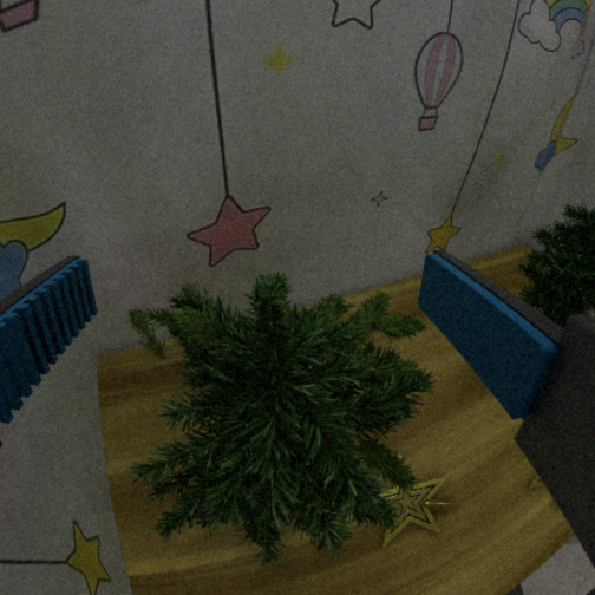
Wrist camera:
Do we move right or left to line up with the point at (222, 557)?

left

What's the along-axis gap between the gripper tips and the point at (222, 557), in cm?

10.1 cm

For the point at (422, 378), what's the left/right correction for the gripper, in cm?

right 12.8 cm

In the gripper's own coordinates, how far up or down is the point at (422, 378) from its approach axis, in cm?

down 12.8 cm

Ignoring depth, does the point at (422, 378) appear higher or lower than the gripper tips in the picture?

lower

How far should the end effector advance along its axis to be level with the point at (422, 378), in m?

0.111 m

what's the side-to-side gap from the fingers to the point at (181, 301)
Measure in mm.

left 57 mm

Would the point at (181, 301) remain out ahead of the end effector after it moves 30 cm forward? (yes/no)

no

